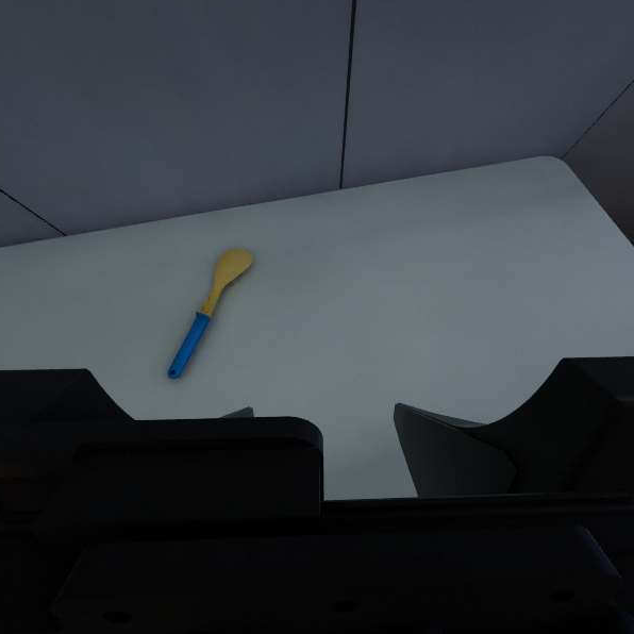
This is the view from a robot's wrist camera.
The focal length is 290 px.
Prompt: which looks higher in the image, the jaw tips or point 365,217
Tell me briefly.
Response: Point 365,217 is higher in the image.

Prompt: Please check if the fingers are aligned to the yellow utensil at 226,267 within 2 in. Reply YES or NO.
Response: NO

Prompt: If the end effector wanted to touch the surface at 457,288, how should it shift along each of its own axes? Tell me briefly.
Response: Go 7.0 in right, 1.6 in down and 8.6 in forward.

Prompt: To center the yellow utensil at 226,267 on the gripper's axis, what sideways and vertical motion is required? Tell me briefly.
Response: It's 4.8 in left and 0.5 in down.

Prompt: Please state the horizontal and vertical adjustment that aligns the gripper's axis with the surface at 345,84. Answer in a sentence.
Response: To point right at the surface at 345,84, I need to shift 1.1 in right and 7.3 in up.

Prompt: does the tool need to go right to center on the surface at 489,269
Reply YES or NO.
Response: YES

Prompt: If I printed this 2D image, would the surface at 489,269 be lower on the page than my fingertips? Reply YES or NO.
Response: NO.

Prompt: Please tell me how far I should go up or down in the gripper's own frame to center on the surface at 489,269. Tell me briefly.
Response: Go 1.0 in down.

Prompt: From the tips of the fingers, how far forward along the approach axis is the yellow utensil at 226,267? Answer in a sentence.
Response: The axial distance from the jaws to the yellow utensil at 226,267 is 9.2 in.

